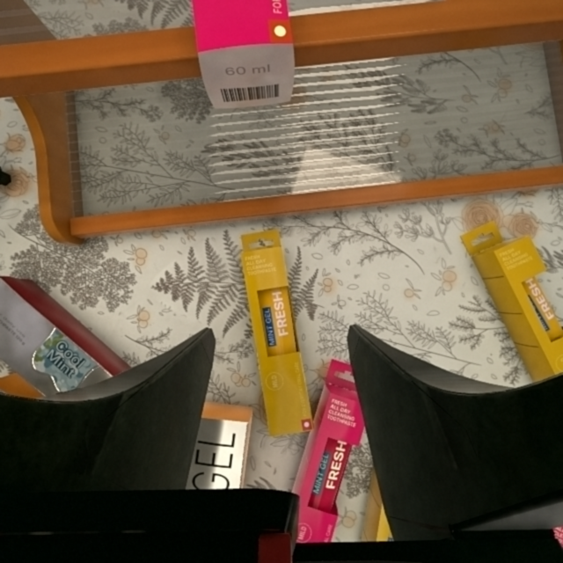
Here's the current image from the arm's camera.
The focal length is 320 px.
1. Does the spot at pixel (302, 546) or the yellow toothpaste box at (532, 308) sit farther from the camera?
The yellow toothpaste box at (532, 308).
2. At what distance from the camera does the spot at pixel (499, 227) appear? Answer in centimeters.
30.8 cm.
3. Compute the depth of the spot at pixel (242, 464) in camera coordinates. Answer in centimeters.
25.8 cm.
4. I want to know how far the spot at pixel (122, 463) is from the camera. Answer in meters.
0.073 m.
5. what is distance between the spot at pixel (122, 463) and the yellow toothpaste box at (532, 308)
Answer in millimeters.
318 mm.
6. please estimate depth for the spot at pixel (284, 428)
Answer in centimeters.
26.2 cm.
